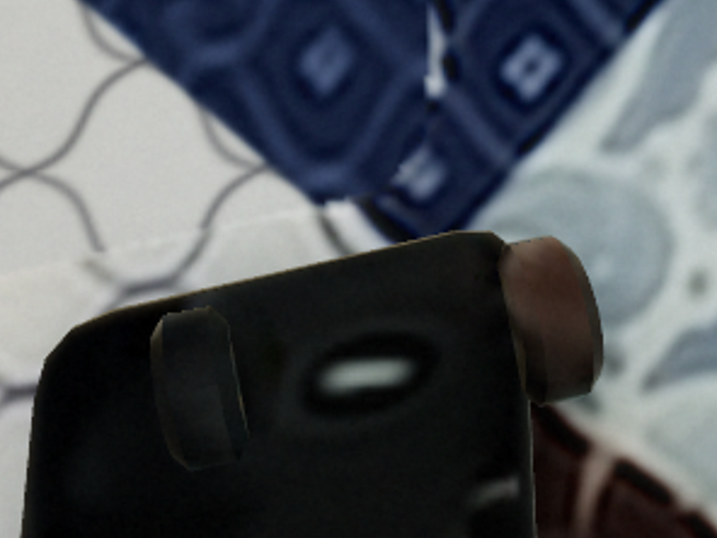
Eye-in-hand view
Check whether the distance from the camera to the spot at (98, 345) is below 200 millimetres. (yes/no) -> Yes.
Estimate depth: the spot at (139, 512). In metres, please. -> About 0.120 metres.
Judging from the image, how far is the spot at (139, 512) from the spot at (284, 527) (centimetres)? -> Best guess: 1.8 centimetres.
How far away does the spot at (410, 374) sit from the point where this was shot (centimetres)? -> Roughly 12.3 centimetres.
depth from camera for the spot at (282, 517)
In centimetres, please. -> About 12.0 centimetres from the camera.
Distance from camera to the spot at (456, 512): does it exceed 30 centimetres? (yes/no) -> No.
